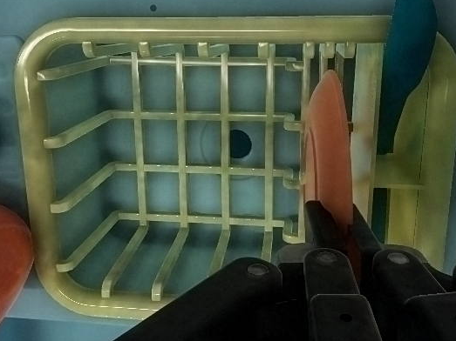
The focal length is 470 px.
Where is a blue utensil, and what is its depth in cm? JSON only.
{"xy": [410, 25], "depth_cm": 16.9}
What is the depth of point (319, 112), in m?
0.172
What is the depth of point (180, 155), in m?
0.267
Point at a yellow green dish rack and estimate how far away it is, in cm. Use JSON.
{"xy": [413, 216], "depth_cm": 20.7}
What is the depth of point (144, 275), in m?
0.253
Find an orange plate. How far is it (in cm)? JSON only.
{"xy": [324, 136], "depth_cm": 16.2}
